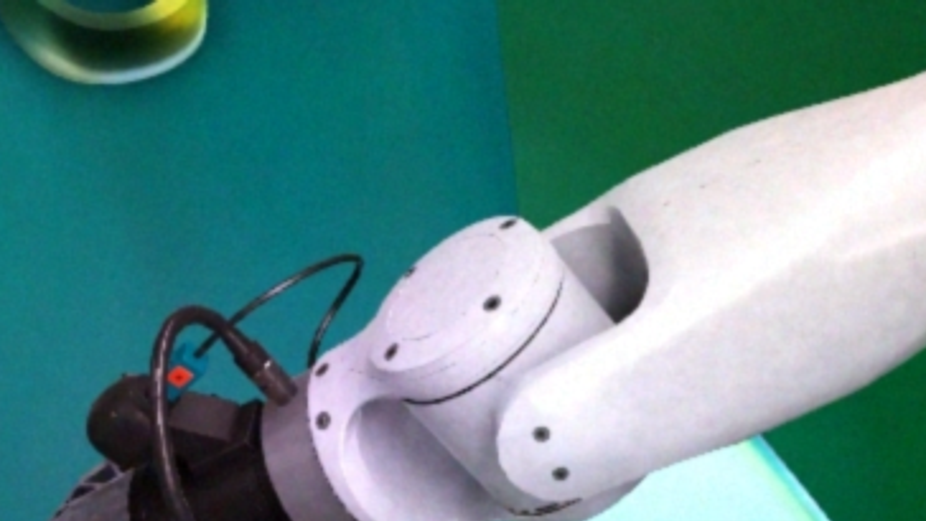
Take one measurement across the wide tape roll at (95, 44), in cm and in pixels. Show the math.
Physical span ≈ 9.8 cm
Edges: (15, 41), (200, 41)
Apparent span = 200 - 15 = 185 px
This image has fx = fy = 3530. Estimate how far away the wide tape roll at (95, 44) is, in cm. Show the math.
Depth = focal length · physical span / apparent span = 3530 · 9.8 / 185 = 187.0 cm
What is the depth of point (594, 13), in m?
3.05
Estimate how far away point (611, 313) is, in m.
1.32
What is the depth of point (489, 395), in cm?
124.3
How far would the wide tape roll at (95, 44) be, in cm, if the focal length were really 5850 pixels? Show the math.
Depth = focal length · physical span / apparent span = 5850 · 9.8 / 185 = 309.9 cm
